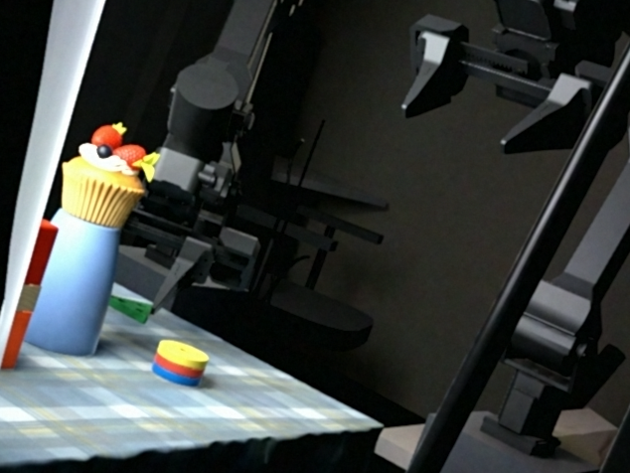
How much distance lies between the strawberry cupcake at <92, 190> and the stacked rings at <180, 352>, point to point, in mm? 157 mm.
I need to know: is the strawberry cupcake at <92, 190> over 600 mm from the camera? Yes.
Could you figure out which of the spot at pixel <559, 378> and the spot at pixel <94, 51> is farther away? The spot at pixel <94, 51>.
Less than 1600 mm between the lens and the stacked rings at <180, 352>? Yes.
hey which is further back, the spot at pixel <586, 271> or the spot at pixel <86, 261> The spot at pixel <586, 271>.
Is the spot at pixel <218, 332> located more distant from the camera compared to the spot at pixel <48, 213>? No.
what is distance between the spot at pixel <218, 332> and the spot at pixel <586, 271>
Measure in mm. 502 mm.
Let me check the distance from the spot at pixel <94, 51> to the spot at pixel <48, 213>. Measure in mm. 285 mm.
